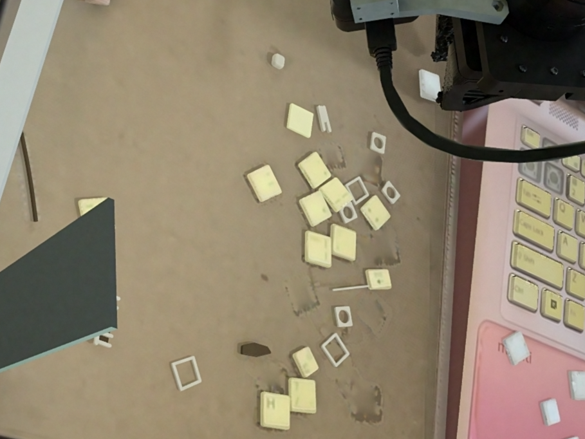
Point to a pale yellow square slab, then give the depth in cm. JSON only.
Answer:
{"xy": [304, 121], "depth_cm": 49.4}

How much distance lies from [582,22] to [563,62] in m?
0.020

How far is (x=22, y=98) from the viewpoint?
1.003ft

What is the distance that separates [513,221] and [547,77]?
11.4cm

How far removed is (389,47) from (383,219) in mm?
98

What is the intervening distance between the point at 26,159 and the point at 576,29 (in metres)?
0.252

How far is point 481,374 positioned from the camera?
19.74 inches

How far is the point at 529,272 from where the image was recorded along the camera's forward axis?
1.762 ft

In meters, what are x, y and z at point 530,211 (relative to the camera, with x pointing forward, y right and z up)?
(0.552, 0.133, 0.004)

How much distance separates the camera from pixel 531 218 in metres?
0.549

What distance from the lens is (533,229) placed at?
54.7 cm

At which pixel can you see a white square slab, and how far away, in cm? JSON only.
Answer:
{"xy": [432, 79], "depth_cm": 56.3}

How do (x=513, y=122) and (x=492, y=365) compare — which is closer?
(x=492, y=365)

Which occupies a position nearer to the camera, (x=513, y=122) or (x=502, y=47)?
(x=502, y=47)

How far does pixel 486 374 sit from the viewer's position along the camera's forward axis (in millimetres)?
504

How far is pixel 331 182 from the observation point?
0.494 metres

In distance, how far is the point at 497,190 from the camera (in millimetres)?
540

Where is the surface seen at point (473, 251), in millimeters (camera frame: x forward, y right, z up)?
(520, 95, -17)
